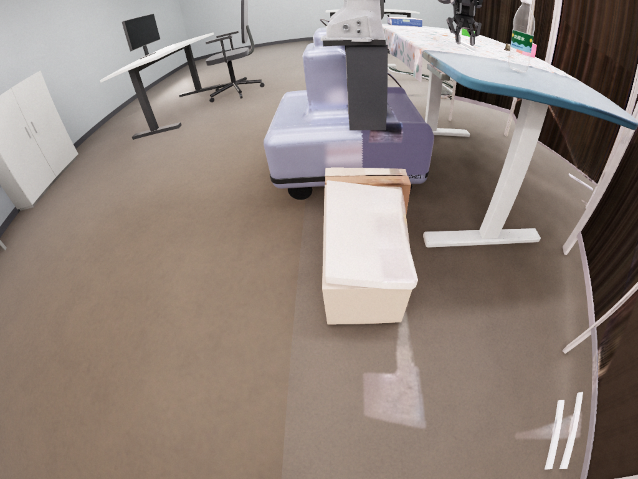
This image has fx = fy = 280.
In this photo, of the spot at pixel (369, 178) and the spot at pixel (379, 256), the one closer to the camera is the spot at pixel (379, 256).
Measured from the camera, the farther of the clear water bottle located at (521, 18) and the spot at pixel (412, 37) is the spot at pixel (412, 37).
Between the white slab located at (366, 239) and the spot at pixel (573, 158), the greater distance from the camera belongs to the spot at pixel (573, 158).
Of the spot at pixel (561, 153) and the spot at pixel (308, 66), the shallower in depth is the spot at pixel (308, 66).
The camera sees the spot at pixel (590, 232) at a depth of 78.6 centimetres.
The segment joining the clear water bottle located at (521, 18) and the white slab located at (366, 239) has a length of 79.9 centimetres.
The 3D distance between the spot at pixel (561, 153) and the spot at pixel (379, 256) comes to 138.7 centimetres.
